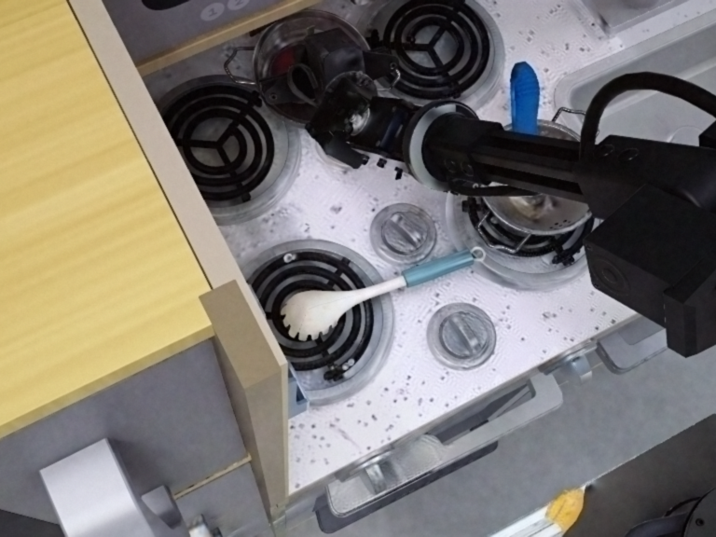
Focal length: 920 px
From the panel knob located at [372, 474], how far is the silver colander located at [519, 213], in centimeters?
~23.6 cm
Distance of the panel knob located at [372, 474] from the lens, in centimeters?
~72.2 cm
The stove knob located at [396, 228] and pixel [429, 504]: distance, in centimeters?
~65.1 cm
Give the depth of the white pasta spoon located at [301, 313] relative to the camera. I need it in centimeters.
~68.0 cm
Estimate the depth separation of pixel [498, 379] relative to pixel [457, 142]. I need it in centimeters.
~24.0 cm
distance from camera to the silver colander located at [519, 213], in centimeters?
~73.1 cm
